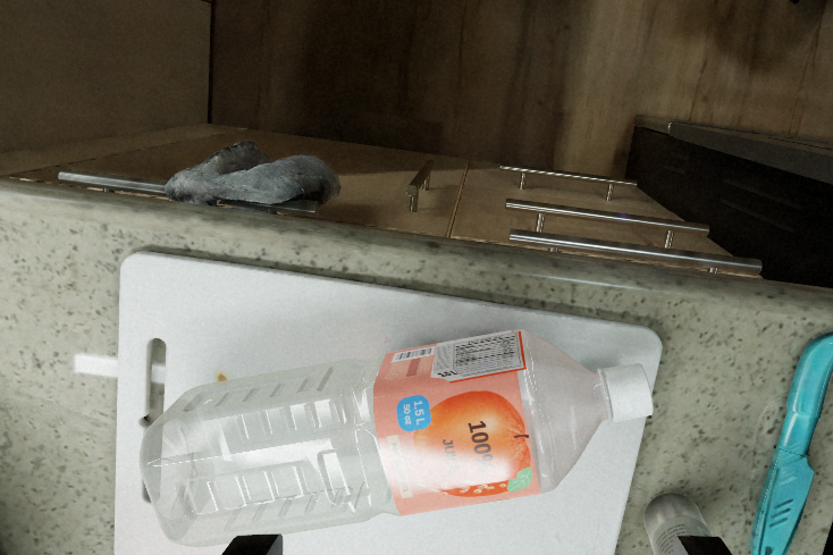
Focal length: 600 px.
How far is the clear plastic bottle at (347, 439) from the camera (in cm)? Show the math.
True span ≈ 27.4 cm
Endpoints: (140, 473), (610, 398)
Span in pixels = sqrt((610 - 140)^2 + (473 - 398)^2) = 476 px
Depth = focal length * true span / span in pixels = 600 * 27.4 / 476 = 34.5 cm
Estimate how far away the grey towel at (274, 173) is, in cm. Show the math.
True span ≈ 14.3 cm
Endpoints: (177, 173), (335, 173)
Span in pixels = 335 - 177 = 158 px
Depth = focal length * true span / span in pixels = 600 * 14.3 / 158 = 54.3 cm
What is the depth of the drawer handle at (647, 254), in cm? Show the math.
True span ≈ 20.5 cm
Endpoints: (508, 237), (761, 269)
Span in pixels = sqrt((761 - 508)^2 + (269 - 237)^2) = 255 px
Depth = focal length * true span / span in pixels = 600 * 20.5 / 255 = 48.2 cm
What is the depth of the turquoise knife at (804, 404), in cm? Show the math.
True span ≈ 8.9 cm
Endpoints: (790, 451), (828, 332)
Span in pixels = sqrt((828 - 790)^2 + (451 - 332)^2) = 125 px
Depth = focal length * true span / span in pixels = 600 * 8.9 / 125 = 42.7 cm
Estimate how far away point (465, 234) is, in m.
0.590
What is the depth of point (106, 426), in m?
0.438
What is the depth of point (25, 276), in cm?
41.3
